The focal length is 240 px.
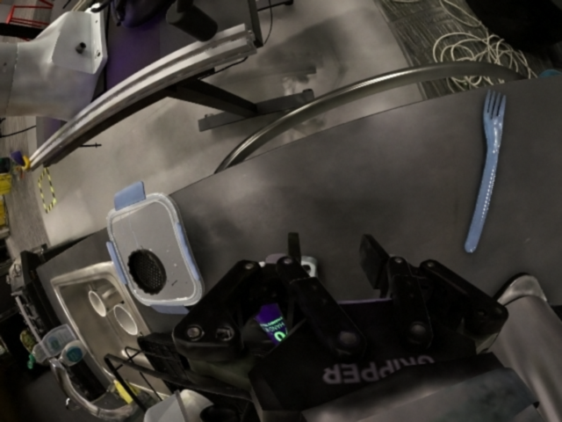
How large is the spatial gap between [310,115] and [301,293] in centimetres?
28.0

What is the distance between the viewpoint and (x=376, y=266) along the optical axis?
0.436 feet

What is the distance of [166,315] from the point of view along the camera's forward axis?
0.368 m

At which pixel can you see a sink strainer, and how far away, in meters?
[139,273], 0.336 meters

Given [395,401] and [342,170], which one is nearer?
[395,401]

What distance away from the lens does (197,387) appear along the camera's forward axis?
20.5 cm

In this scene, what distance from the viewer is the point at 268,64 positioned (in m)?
1.037

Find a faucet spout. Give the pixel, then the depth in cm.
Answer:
(55,367), 30.9 cm

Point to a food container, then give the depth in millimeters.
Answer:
(130,221), 324 millimeters

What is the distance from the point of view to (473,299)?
3.17 inches

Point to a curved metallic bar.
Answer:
(409, 74)

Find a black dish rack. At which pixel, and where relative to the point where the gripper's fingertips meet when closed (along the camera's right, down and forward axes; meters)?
(228,390), offset (-0.085, 0.157, 0.029)

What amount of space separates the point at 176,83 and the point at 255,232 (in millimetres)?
215

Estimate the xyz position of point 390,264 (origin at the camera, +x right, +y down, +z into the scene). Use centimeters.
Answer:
(5.7, 2.8, 11.6)

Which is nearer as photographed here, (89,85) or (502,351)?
(502,351)

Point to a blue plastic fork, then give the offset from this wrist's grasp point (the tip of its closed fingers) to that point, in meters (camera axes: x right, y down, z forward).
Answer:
(483, 198), offset (0.179, -0.037, 0.027)

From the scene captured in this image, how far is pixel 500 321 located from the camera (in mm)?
65

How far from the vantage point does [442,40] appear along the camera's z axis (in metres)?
0.775

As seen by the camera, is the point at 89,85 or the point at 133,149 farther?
the point at 133,149

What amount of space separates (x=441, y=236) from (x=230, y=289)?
230 mm

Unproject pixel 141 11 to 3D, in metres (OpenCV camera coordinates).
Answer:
(-0.176, -0.252, 0.201)

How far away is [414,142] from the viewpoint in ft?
0.690

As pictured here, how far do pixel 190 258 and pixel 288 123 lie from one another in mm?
218
